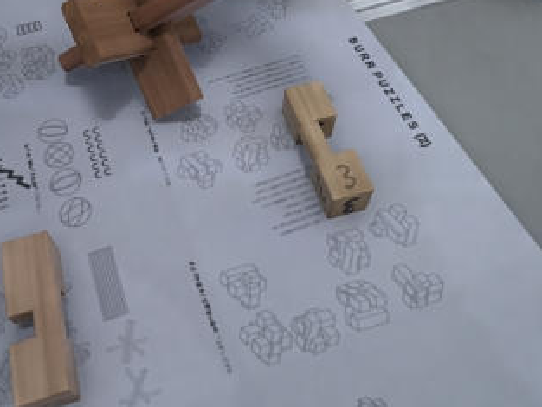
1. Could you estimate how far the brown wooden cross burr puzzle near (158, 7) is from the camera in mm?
around 229 mm
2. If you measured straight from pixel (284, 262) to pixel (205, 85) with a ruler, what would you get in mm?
around 102 mm
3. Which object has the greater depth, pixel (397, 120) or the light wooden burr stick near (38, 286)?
pixel (397, 120)
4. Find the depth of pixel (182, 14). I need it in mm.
around 244 mm
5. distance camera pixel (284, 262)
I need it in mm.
around 236 mm
